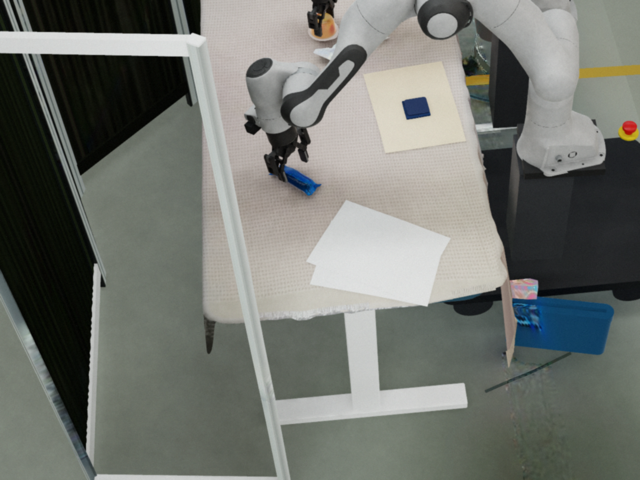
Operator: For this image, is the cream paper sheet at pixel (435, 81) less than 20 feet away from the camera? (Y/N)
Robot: Y
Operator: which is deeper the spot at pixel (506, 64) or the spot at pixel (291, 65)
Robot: the spot at pixel (506, 64)
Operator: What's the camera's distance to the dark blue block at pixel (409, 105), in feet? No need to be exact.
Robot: 11 feet
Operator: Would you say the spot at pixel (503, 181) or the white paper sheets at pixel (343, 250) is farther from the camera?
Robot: the spot at pixel (503, 181)
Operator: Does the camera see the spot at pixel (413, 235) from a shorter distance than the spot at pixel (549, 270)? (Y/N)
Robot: Y
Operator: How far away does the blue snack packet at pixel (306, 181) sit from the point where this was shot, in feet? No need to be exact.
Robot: 10 feet
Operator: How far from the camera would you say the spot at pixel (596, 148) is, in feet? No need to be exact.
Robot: 10 feet
